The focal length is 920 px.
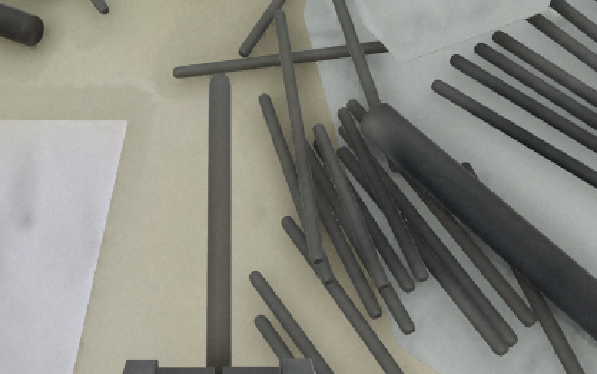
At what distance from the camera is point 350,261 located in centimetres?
24.2

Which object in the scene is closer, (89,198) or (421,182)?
(421,182)

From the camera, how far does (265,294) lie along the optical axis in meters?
0.243

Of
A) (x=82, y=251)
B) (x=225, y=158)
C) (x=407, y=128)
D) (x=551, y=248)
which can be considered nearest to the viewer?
(x=225, y=158)

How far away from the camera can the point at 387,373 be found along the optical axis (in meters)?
0.227

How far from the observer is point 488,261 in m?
0.235

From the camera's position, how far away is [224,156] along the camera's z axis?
144 millimetres

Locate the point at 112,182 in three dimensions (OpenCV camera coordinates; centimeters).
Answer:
(-5.6, -0.1, 27.3)

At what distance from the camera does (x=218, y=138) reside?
0.477ft

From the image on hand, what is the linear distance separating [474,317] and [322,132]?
0.220 feet

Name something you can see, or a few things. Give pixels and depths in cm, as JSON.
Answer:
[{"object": "thick dark grey rod", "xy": [576, 288], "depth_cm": 21.6}]

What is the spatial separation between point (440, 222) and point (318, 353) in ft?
0.154

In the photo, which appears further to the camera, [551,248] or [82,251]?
[82,251]

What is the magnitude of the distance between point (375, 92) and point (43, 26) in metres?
0.120

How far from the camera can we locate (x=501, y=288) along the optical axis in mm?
230

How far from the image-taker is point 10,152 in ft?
0.944

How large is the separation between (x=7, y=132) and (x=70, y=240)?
4.9cm

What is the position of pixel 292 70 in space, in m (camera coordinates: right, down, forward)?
(-0.002, -0.034, 0.273)
